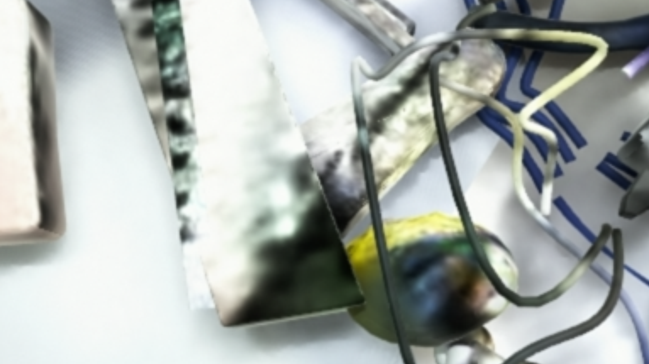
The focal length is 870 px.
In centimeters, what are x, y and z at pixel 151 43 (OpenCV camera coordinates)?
(-6.8, -5.5, 34.0)

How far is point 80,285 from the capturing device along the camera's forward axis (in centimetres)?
36.9

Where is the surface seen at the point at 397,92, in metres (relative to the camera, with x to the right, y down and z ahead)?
(0.029, -0.036, 0.343)

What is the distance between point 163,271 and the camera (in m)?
0.37

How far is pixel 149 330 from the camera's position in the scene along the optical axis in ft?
1.19

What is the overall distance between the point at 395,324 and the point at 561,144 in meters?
0.11

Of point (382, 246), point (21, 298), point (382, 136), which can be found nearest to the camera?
point (382, 246)

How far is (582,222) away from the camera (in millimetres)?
360

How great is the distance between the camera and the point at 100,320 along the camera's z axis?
36.5cm

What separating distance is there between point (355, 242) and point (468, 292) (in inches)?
1.85

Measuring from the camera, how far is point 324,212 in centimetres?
32.4

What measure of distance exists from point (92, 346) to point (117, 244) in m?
0.04

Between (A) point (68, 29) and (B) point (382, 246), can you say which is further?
(A) point (68, 29)

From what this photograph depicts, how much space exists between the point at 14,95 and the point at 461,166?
18.4 cm

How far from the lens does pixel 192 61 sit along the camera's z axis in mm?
338

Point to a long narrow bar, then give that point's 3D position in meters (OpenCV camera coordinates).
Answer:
[395,38], at (0.029, -0.059, 0.353)

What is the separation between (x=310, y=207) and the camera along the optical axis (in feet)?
1.07

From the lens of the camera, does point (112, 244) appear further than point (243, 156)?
Yes
